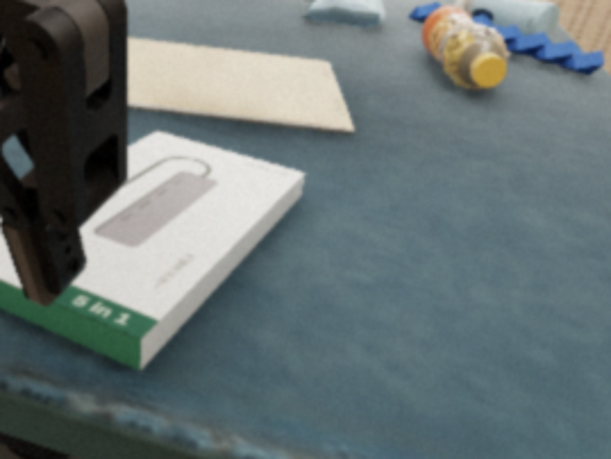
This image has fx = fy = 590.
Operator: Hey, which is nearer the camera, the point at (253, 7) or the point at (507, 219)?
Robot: The point at (507, 219)
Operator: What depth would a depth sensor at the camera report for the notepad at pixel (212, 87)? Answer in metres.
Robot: 0.54 meters
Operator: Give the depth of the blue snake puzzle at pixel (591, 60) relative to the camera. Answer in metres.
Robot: 0.81 meters
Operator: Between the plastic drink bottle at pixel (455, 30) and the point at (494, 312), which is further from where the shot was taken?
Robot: The plastic drink bottle at pixel (455, 30)
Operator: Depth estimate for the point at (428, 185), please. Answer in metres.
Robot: 0.44 meters
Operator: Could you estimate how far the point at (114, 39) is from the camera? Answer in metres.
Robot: 0.13 meters
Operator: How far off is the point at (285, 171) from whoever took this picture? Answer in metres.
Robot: 0.38 meters
